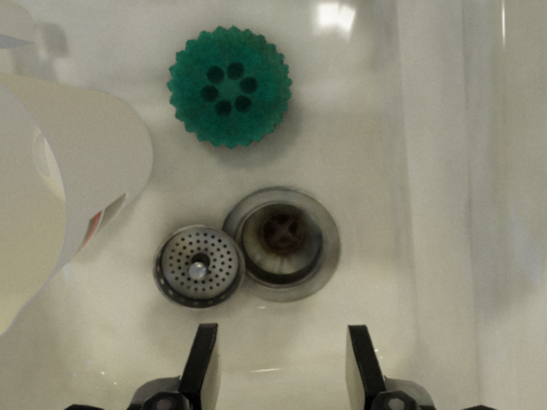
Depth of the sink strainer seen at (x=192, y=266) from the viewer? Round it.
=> 43cm
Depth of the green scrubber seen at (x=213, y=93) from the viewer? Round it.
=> 40cm
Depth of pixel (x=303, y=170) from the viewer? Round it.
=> 45cm
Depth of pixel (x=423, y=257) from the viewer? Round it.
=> 40cm
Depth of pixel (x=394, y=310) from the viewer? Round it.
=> 47cm
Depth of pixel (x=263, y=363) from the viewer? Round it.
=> 49cm
